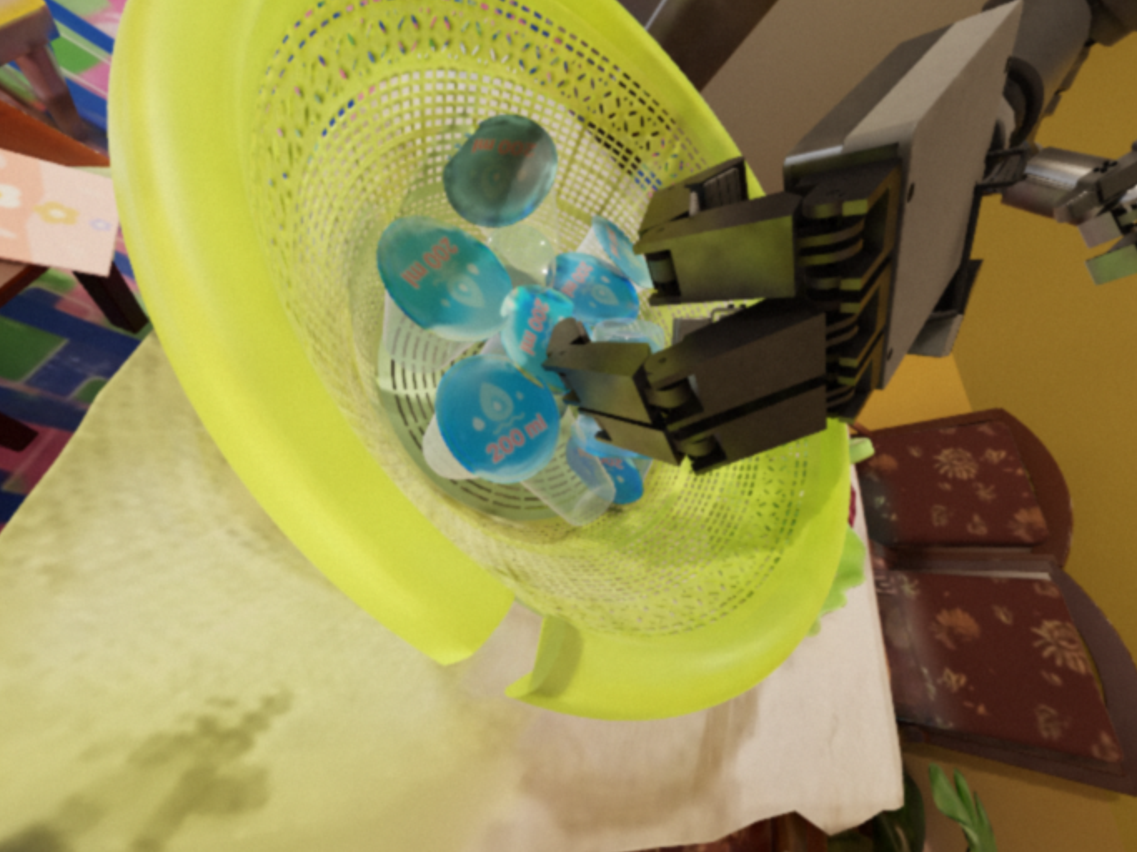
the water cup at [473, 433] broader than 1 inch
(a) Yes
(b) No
a
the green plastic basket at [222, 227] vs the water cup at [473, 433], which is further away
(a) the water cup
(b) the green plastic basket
a
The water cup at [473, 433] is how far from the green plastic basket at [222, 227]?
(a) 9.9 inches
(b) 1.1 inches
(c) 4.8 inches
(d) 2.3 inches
c
